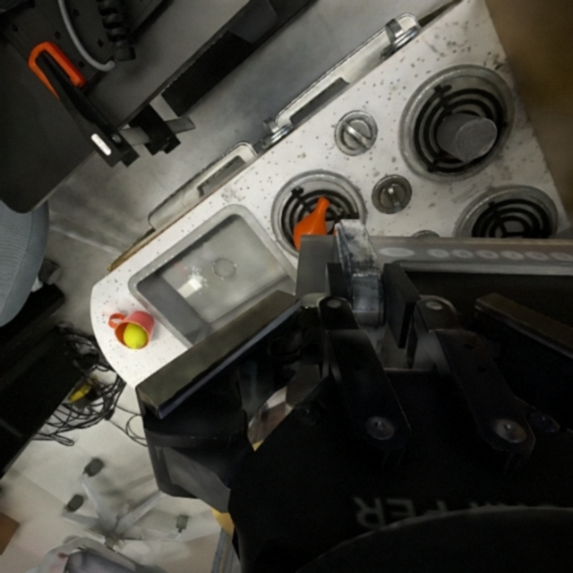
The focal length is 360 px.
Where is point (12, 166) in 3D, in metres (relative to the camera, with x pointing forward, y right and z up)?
(0.368, -0.276, 0.121)

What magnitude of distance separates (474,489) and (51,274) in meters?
1.39

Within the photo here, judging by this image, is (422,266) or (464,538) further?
(422,266)

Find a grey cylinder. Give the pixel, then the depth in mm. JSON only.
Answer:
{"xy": [465, 132], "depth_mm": 383}

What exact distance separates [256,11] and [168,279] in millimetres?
504

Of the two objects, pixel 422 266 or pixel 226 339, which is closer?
pixel 226 339

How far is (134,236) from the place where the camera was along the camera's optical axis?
3.847 feet

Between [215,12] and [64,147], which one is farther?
[64,147]

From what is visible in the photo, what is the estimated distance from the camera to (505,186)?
47.8cm

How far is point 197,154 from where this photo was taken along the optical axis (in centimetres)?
103.4

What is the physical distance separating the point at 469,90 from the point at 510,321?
0.41 m

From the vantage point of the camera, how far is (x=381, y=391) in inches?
3.16

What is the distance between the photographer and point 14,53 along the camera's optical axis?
0.32m

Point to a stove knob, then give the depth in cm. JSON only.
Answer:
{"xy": [389, 195], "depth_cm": 48.6}

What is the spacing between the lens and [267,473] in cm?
7.0

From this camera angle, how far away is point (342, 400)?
85mm

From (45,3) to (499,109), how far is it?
0.46 meters

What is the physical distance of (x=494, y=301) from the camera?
11.8 cm

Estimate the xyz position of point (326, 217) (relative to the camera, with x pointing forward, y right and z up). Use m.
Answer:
(0.514, 0.056, 0.098)
